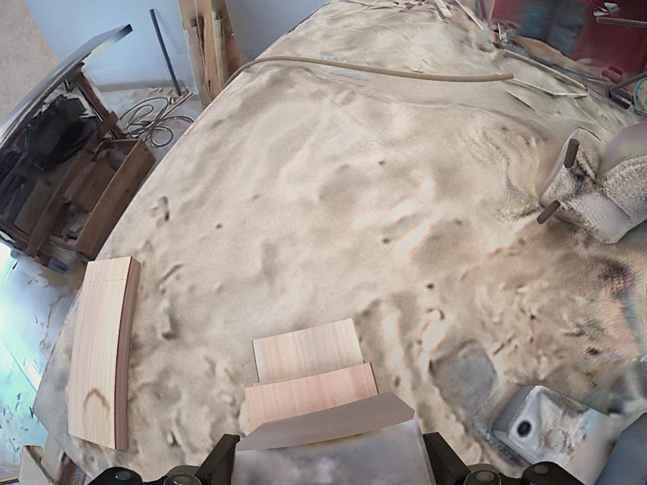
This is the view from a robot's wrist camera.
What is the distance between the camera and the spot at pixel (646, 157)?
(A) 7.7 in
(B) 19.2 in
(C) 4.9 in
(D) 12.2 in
(C)
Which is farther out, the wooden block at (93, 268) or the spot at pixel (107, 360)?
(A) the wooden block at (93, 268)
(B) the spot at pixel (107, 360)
(A)
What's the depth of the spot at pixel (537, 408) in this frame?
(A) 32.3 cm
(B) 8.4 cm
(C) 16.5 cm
(C)
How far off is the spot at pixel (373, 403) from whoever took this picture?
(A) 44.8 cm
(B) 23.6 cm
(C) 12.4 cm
(C)
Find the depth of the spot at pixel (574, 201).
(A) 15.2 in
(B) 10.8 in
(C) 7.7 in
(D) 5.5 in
(C)
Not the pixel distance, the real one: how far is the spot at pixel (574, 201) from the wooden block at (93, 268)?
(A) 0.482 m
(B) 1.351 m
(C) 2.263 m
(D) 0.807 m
(A)
